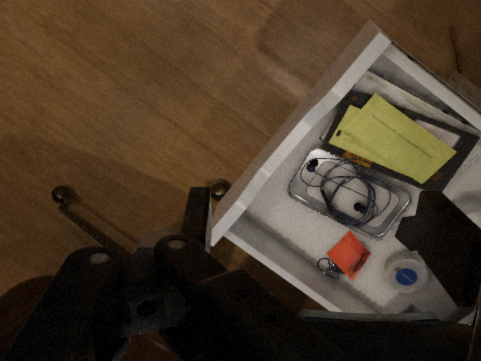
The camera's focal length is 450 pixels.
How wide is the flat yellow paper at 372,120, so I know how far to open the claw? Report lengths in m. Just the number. 0.061
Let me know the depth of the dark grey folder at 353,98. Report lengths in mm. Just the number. 554
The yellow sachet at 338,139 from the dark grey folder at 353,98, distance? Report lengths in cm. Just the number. 5.5
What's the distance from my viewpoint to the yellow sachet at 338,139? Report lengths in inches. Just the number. 22.6
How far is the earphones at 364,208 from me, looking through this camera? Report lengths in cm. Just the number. 61.3
